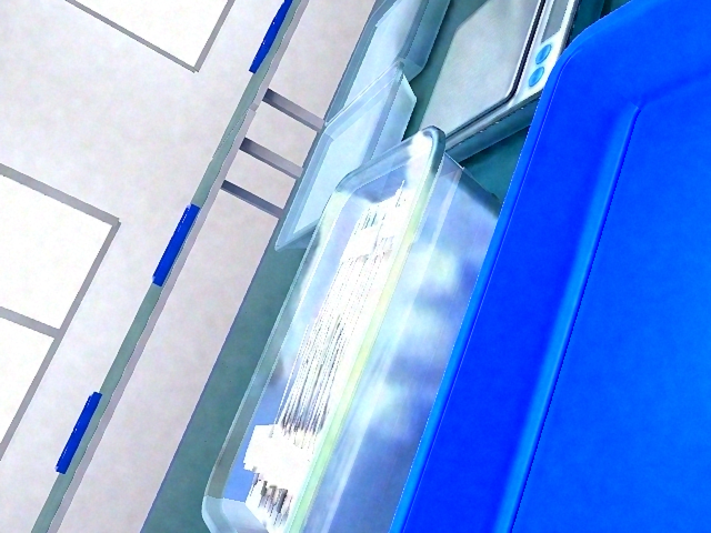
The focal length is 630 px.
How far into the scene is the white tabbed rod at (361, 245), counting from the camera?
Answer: 29.8 cm
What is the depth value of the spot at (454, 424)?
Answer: 21.8 cm
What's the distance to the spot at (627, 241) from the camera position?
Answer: 22.1 cm
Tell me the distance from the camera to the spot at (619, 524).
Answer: 17.4 cm
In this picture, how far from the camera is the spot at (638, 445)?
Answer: 18.0 cm
